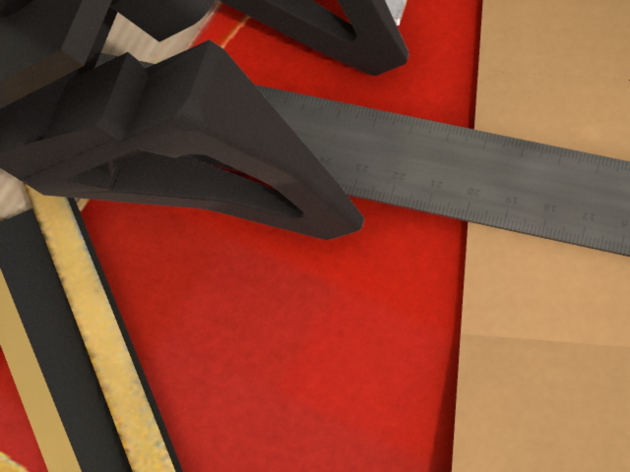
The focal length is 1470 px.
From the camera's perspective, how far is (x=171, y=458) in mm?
351

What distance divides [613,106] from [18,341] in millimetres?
168

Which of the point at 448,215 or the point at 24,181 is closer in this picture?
the point at 24,181

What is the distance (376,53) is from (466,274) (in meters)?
0.07

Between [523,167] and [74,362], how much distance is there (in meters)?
0.13

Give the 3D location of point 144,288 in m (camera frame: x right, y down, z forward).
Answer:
(-0.044, 0.014, 0.376)

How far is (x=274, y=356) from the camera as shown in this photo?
1.199ft

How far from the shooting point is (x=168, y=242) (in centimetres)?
38.3

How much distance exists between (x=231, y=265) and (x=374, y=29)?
0.07 m

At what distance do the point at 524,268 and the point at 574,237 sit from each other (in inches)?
0.61

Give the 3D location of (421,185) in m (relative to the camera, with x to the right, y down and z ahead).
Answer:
(0.028, -0.013, 0.382)

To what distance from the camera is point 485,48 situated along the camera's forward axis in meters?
0.40

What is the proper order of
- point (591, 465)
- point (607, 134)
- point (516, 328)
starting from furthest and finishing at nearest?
1. point (607, 134)
2. point (516, 328)
3. point (591, 465)

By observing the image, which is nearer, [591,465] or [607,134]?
[591,465]

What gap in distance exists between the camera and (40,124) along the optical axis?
0.34 meters

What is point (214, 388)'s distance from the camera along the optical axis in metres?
0.36

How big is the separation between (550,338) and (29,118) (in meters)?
0.14

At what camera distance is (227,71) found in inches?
12.36

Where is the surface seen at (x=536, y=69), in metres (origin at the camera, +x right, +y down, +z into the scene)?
(0.061, -0.045, 0.400)

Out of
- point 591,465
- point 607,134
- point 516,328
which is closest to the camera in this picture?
point 591,465

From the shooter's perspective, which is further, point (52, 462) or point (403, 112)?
point (403, 112)

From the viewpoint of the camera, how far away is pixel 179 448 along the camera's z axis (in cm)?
35.5

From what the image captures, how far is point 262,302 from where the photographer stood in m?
0.37
